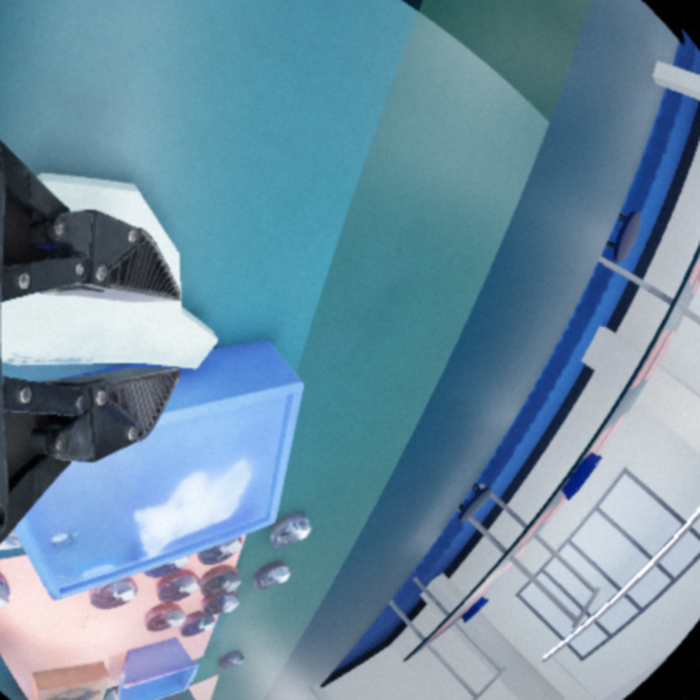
Relative to the camera, is the surface at column 151, row 466 nearer than the blue tray at column 147, row 667? Return a boolean.
true
For the brown fixture at column 93, row 682 and the surface at column 388, row 565, which is farther from the camera?
The surface at column 388, row 565 is farther.
What's the range from the camera to the surface at column 501, row 33? Give it in mm.
Somewhere near 362 mm.
Please report the distance between the lens and the surface at column 159, row 481. Give it in mm.
Estimated at 317 mm.
what is distance of the surface at column 94, row 326 to the camera
Give it in mm.
Approximately 245 mm.
What's the z-distance of the surface at column 269, row 383 from the camera? Give it in mm.
Approximately 346 mm.
How far does the camera sit from the surface at column 286, row 167? Give it in mm.
Estimated at 317 mm.
